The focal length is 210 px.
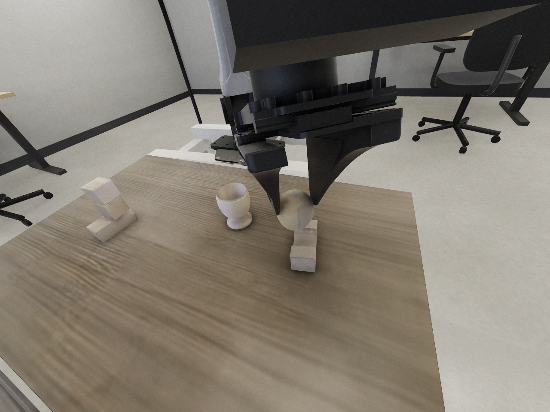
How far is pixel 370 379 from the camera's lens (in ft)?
0.594

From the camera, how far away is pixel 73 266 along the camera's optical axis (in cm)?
30.8

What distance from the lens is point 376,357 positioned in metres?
0.192

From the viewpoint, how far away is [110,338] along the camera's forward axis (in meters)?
0.227

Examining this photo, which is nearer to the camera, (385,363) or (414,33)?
(414,33)

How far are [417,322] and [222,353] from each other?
193 millimetres

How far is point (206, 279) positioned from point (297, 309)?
0.393ft

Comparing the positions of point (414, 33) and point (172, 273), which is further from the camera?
point (172, 273)

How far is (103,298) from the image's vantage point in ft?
0.869

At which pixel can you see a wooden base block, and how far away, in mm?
[102,228], 330 mm

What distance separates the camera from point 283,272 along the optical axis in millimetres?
267

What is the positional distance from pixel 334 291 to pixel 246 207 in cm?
16.0

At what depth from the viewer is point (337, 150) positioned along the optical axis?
6.04 inches

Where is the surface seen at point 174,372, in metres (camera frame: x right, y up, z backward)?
(-0.094, -0.156, -0.199)

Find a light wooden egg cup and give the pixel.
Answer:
(233,209)

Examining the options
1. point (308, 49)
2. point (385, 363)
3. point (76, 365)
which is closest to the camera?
point (308, 49)

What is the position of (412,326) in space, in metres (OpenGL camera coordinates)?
(0.134, -0.118, -0.208)

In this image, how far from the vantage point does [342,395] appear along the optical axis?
17.5cm

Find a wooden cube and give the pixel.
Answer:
(114, 206)

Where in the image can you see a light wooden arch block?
(304, 249)
